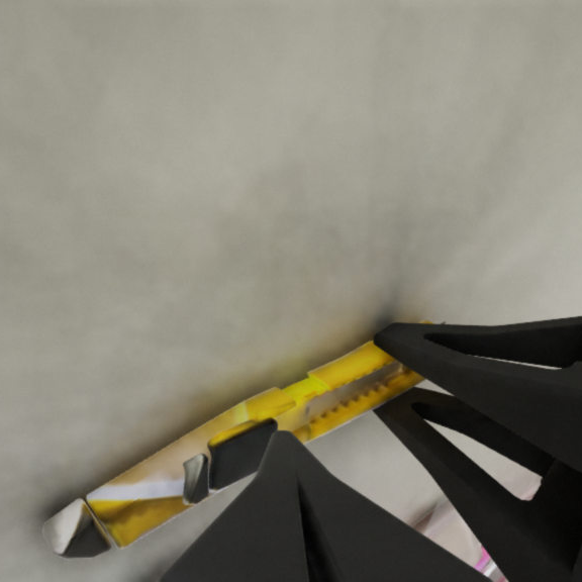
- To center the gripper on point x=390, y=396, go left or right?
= right
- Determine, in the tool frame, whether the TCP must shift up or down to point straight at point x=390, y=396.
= Down.
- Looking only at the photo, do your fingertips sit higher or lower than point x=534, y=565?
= Higher.
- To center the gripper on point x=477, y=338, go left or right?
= right
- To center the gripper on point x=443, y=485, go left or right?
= right
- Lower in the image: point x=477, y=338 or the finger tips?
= The finger tips.
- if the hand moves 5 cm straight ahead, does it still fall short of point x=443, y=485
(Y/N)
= N.
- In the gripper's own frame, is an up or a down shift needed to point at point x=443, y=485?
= Down.
